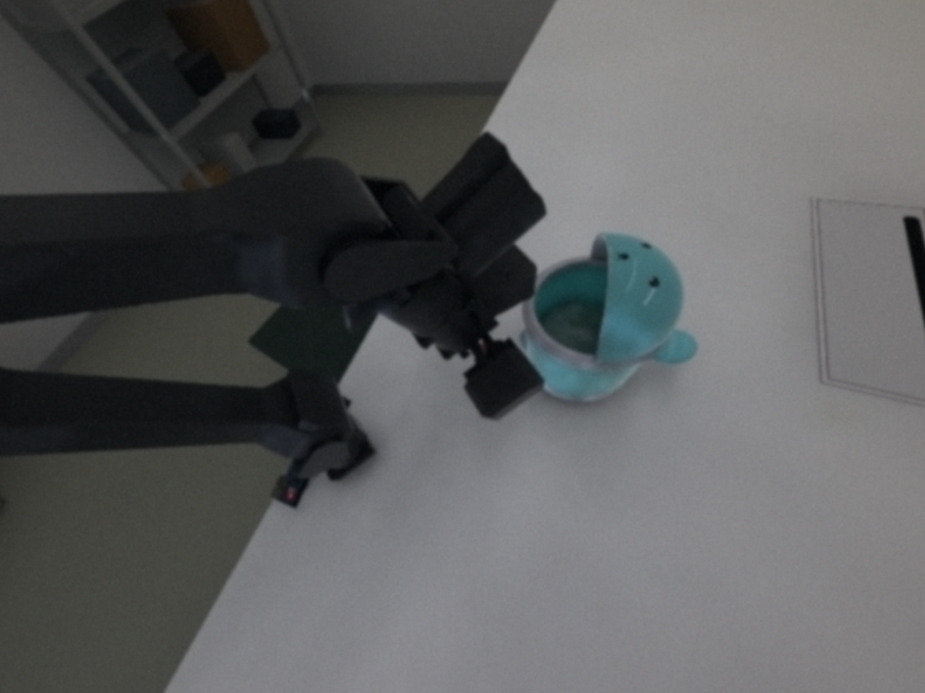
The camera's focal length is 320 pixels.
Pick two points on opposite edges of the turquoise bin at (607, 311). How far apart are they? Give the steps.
Actual span ≈ 14.6 cm
Opposite edges: (577, 257), (630, 376)
Apparent span = √((630 - 577)² + (376 - 257)²) = 130 px
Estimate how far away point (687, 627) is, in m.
0.30
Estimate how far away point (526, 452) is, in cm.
40.1
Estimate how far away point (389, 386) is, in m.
0.48
